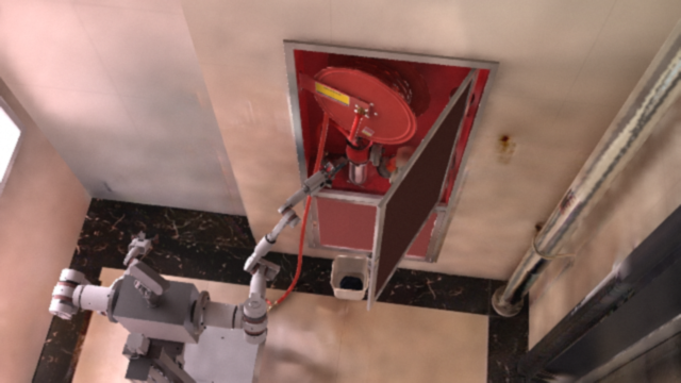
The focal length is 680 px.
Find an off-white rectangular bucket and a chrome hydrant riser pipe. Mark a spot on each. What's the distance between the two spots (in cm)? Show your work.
Off-white rectangular bucket: pixel (359, 269), depth ≈ 391.4 cm
Chrome hydrant riser pipe: pixel (356, 176), depth ≈ 312.8 cm
Offset in the image plane ≈ 52.1 cm
Depth offset = 391.4 − 312.8 = 78.6 cm
Distance = √(offset in the image plane² + depth offset²) = √(52.1² + 78.6²) = 94.3 cm
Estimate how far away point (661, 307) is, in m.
2.371
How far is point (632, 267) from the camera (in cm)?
221.3
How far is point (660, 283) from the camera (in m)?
2.175
